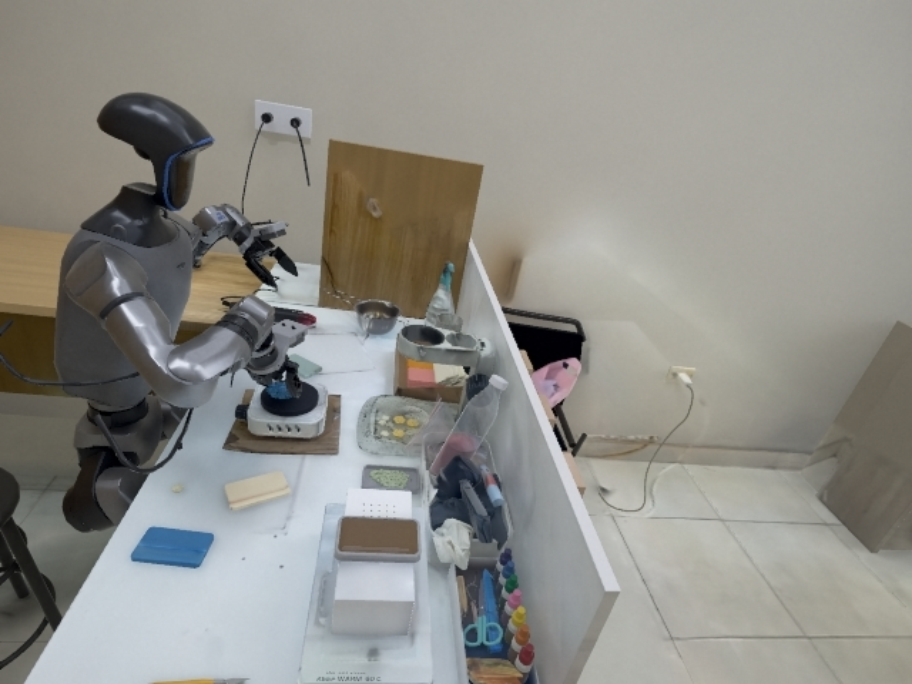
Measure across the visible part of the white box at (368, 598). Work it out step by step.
Actual size ~ 8.4 cm
Endpoints: (335, 597), (414, 600)
Size in pixels = sqrt((414 - 335)**2 + (600 - 597)**2) = 79 px
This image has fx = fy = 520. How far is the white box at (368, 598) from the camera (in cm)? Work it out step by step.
Depth = focal length * actual size / size in pixels = 520 * 8.4 / 79 = 55.3 cm
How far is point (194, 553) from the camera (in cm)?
70.9
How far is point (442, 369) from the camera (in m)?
1.18
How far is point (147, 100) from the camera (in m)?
0.71
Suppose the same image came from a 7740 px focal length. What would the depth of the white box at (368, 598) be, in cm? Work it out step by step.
Depth = focal length * actual size / size in pixels = 7740 * 8.4 / 79 = 823.0 cm
